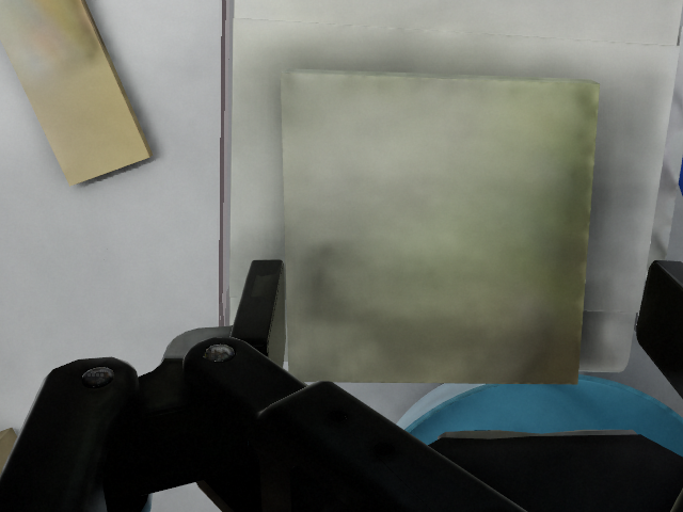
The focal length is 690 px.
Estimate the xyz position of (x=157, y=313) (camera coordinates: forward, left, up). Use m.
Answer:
(0.336, 0.088, -0.027)

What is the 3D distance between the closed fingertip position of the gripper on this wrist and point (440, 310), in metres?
0.012

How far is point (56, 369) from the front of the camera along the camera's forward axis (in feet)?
0.364

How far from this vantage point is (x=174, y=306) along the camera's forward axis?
33.5 cm

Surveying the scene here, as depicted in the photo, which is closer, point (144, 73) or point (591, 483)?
point (591, 483)

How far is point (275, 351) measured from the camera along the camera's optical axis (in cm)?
13.9

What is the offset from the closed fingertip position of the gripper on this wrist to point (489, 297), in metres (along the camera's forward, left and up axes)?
(0.005, -0.010, -0.006)

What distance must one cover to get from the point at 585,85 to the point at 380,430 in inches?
4.49

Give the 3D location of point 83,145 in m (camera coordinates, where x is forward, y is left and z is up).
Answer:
(0.308, 0.113, 0.048)

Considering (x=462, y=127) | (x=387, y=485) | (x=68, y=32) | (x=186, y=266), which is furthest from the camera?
(x=186, y=266)

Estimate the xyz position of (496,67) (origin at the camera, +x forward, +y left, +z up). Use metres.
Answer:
(0.176, -0.040, 0.048)

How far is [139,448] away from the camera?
0.364ft

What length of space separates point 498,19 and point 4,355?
28.2 cm

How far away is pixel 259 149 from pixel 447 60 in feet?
0.174

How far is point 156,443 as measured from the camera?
11.2 cm

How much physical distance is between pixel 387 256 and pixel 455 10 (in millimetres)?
64

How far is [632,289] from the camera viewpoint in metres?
0.190

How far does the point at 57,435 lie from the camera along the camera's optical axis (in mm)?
96

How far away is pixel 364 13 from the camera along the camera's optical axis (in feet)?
0.571

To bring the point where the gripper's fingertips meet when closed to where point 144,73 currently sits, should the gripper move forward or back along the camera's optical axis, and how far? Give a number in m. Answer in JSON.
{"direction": "forward", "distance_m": 0.136}

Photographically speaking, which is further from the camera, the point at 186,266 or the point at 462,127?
the point at 186,266

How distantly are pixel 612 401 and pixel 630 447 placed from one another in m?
0.234

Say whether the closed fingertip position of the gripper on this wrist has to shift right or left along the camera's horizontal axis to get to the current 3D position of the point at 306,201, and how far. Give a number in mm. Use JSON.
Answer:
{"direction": "left", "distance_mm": 37}

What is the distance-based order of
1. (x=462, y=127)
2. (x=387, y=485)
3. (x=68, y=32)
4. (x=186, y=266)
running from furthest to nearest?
(x=186, y=266) → (x=68, y=32) → (x=462, y=127) → (x=387, y=485)

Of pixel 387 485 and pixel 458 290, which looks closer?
pixel 387 485

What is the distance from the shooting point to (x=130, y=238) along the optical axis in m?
0.327

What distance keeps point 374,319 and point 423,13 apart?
79 millimetres
